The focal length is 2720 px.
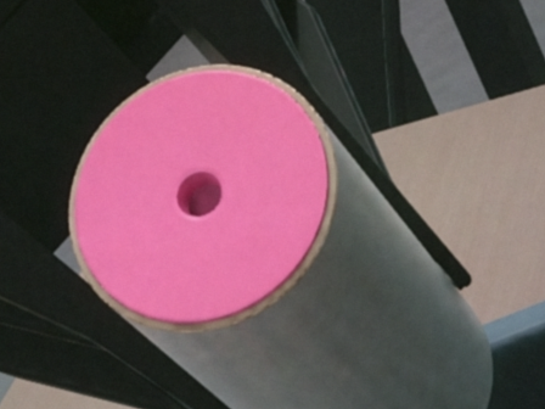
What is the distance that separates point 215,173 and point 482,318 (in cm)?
75.5

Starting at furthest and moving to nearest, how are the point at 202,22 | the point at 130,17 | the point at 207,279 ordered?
the point at 130,17 > the point at 202,22 > the point at 207,279

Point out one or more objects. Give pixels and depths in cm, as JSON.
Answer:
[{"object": "white lint roller refill", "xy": [367, 359], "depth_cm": 43.5}]

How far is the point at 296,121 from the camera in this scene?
0.409 metres

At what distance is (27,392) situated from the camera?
129.0 centimetres

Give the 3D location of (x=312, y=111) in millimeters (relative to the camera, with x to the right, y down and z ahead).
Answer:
(6, -14, 409)

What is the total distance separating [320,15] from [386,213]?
148.2cm

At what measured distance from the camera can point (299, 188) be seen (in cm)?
40.5

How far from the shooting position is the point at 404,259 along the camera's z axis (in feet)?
1.437

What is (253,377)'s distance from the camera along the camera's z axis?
42.4cm

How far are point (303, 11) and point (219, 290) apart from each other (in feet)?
0.425

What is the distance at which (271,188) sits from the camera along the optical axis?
0.406 metres

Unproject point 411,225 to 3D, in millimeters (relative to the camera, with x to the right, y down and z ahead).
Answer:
(24, 4, 469)

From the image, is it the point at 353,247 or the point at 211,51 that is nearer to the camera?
the point at 353,247

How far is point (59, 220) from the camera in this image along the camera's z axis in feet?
1.715

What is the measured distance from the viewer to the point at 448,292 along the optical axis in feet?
1.532

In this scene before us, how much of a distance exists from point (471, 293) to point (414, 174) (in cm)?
15.1

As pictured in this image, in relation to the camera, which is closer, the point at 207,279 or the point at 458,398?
the point at 207,279
